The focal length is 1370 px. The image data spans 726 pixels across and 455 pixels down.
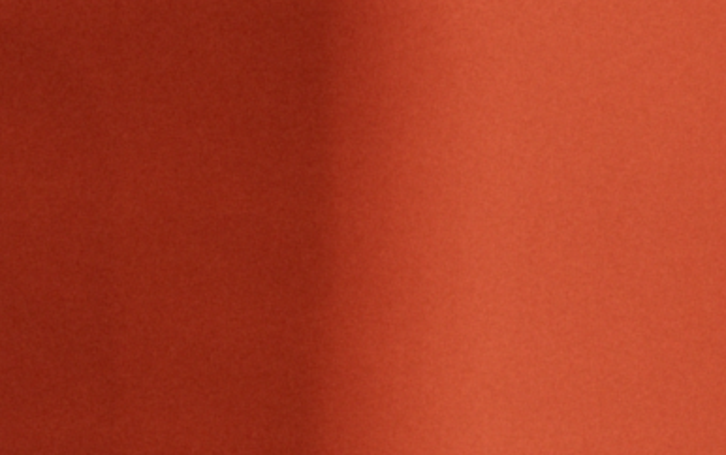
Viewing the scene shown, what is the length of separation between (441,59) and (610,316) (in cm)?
1.0

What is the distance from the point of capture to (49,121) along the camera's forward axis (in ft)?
0.14

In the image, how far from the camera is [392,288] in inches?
1.77

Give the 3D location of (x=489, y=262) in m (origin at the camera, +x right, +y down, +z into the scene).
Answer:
(0.004, 0.001, 0.045)

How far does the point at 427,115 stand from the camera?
0.04m

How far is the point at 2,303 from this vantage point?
0.05m

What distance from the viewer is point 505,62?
0.141 ft

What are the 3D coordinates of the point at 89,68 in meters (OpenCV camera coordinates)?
(-0.009, -0.005, 0.044)

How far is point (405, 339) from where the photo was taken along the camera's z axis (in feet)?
0.15

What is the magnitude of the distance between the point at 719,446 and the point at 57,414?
0.02 meters

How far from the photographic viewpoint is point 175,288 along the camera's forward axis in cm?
4.5

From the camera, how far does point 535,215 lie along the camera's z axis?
0.04 metres

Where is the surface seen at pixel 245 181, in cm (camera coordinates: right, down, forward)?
(-0.4, -0.1, 4.4)

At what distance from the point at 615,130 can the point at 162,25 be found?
15mm

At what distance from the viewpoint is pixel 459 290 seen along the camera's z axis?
0.04m
